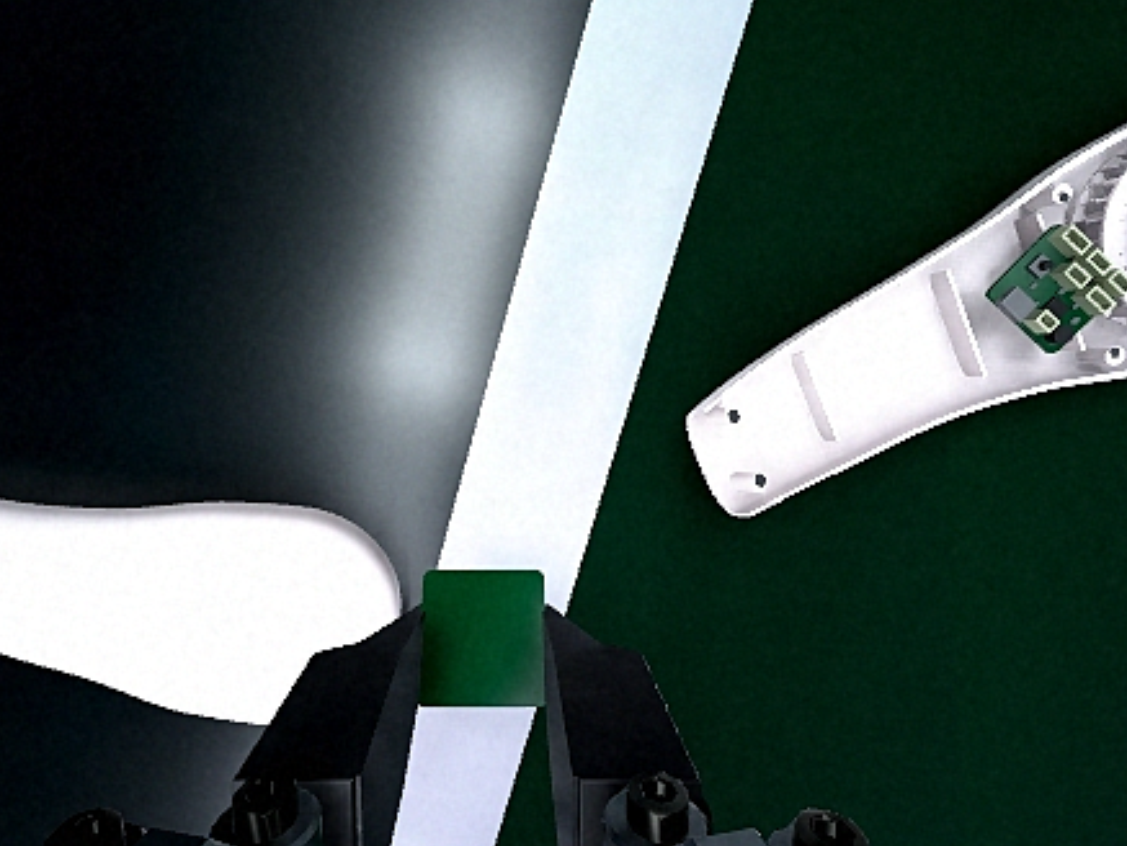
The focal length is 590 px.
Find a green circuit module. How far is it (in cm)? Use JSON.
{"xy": [470, 664], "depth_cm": 10.5}
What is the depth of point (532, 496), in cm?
17.6
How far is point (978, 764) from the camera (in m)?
0.19
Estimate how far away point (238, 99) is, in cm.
16.3
